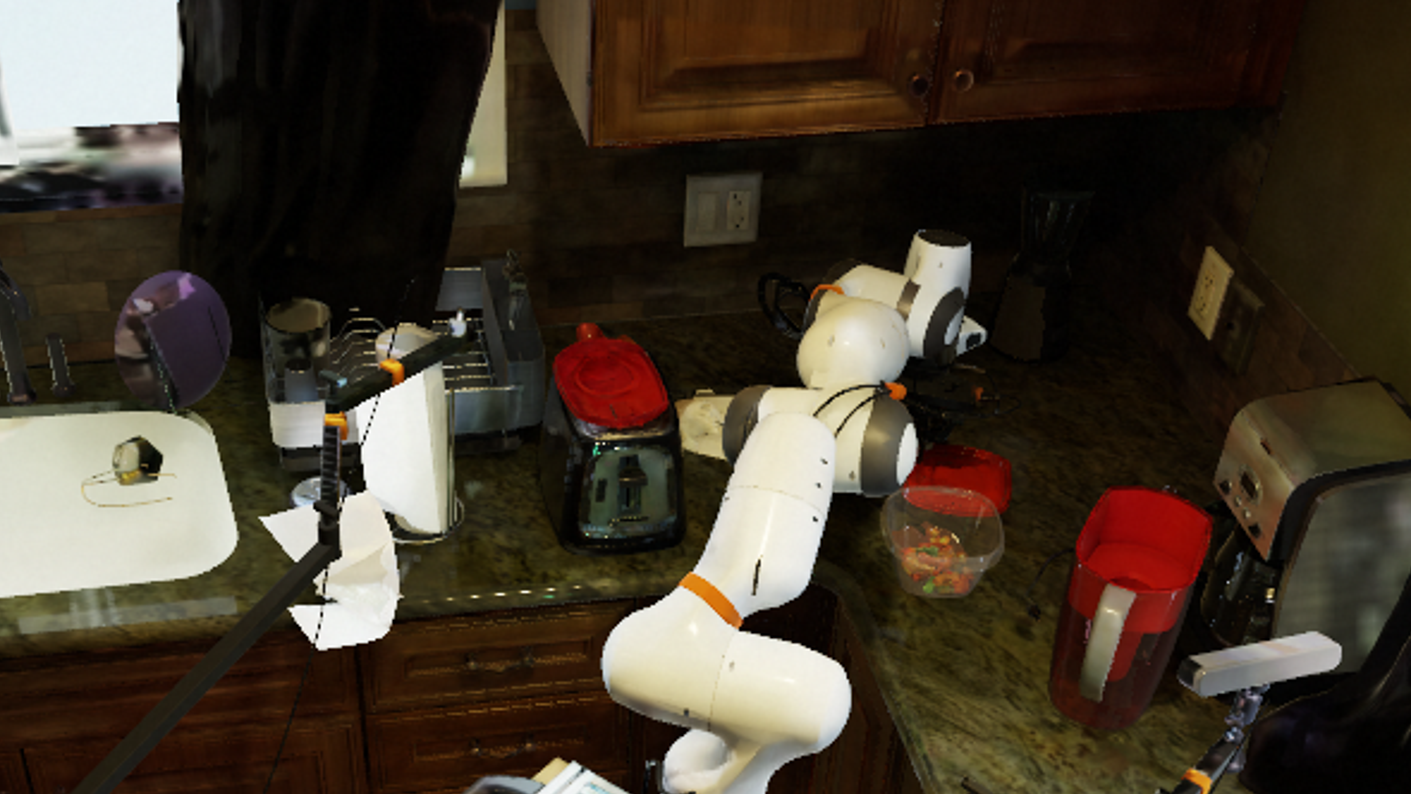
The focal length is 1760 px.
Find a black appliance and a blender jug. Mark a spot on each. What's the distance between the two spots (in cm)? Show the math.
Black appliance: pixel (632, 479), depth ≈ 227.2 cm
Blender jug: pixel (1046, 211), depth ≈ 262.9 cm
Gap across the image ≈ 74.0 cm
Depth gap = 262.9 − 227.2 = 35.7 cm
Distance = √(gap across the image² + depth gap²) = √(74.0² + 35.7²) = 82.2 cm
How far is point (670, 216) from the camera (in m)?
2.71
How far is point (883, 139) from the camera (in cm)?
270.9
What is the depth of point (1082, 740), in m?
2.15
